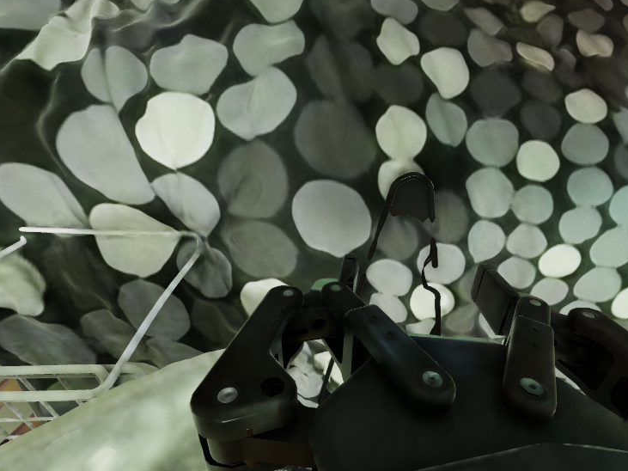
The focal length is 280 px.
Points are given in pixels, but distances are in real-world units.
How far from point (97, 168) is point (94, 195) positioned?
32mm

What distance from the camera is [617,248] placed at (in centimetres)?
23.8

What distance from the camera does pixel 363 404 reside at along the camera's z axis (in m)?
0.064

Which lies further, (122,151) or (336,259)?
(122,151)

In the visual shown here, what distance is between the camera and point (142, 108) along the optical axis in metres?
0.346

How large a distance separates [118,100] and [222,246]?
175 millimetres

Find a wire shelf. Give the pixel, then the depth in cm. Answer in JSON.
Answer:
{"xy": [80, 369], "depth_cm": 23.0}

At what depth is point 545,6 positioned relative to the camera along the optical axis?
0.321m

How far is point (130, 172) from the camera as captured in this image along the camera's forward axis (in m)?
0.351

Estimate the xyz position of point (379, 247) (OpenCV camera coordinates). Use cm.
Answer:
(7.8, 1.6, 30.1)

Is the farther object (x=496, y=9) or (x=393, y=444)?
(x=496, y=9)

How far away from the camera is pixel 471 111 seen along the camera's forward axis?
0.909ft

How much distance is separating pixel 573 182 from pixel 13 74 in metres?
0.573

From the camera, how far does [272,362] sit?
0.253ft

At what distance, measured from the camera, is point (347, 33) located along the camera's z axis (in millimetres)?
321

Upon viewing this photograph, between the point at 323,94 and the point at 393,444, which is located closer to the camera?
the point at 393,444

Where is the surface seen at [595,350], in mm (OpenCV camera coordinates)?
(115, 47, 90)
